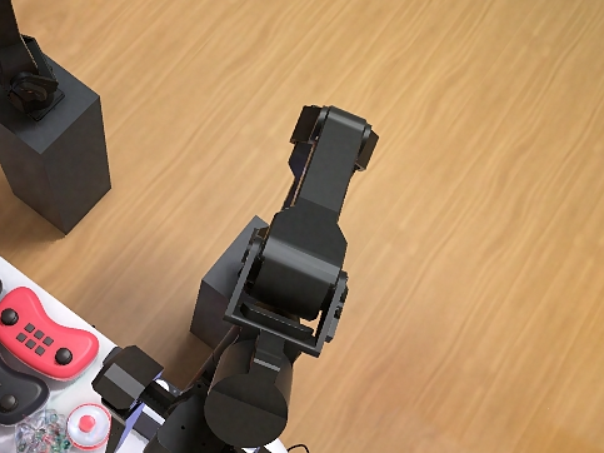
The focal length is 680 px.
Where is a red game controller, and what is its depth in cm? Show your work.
Position in the image: (46, 342)
Edges: (23, 363), (53, 321)
Size in pixels = √((53 - 23)² + (363 - 321)²) = 52 px
Physical size ≈ 7.0 cm
Depth = focal length · physical size / size in pixels = 680 · 7.0 / 52 = 91.5 cm
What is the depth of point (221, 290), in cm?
104.5
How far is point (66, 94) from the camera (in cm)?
109.8
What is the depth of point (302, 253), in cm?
50.1
